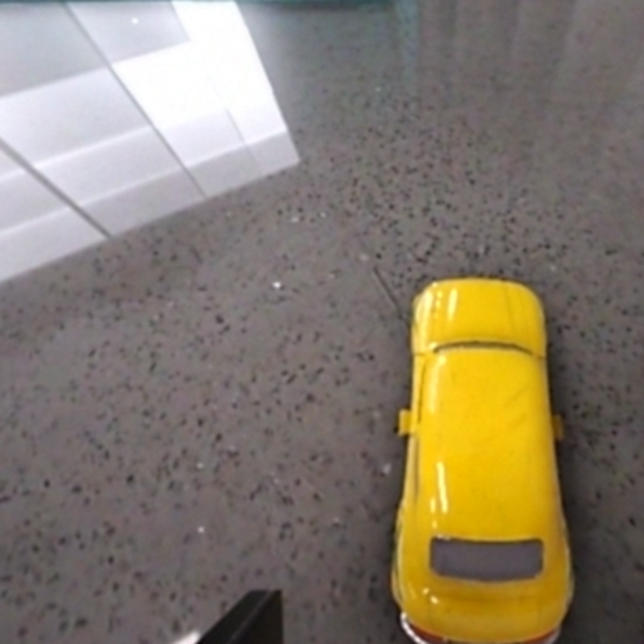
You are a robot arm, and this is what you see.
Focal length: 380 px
[INFO] farthest of the spot at pixel (434,477) and the yellow toy car at (469,336): The yellow toy car at (469,336)
[INFO] farthest of the spot at pixel (64,449) and the spot at pixel (171,105): The spot at pixel (171,105)
[INFO] farthest of the spot at pixel (466,42) and the spot at pixel (162,556): The spot at pixel (466,42)
